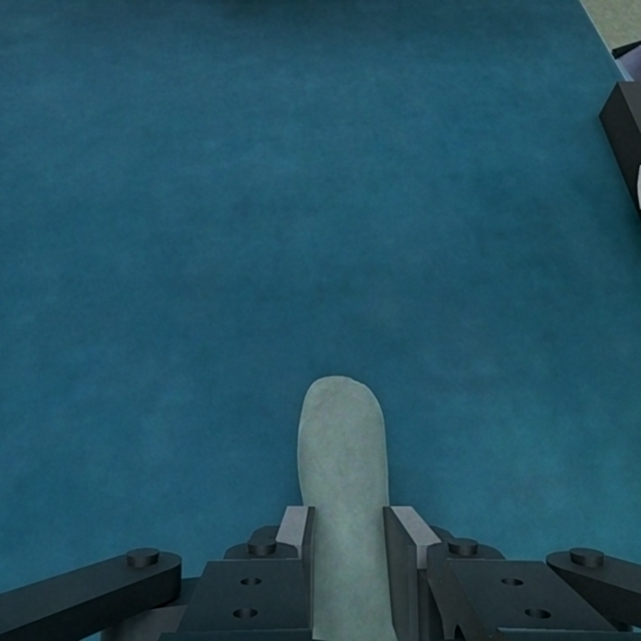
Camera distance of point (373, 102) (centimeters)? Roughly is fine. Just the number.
28

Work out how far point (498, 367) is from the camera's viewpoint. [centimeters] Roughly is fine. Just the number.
21

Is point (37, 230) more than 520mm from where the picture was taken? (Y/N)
N

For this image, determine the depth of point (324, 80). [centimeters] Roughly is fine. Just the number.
29

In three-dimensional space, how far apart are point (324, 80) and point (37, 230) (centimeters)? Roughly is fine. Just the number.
16

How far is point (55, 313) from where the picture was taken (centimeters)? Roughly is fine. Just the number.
22

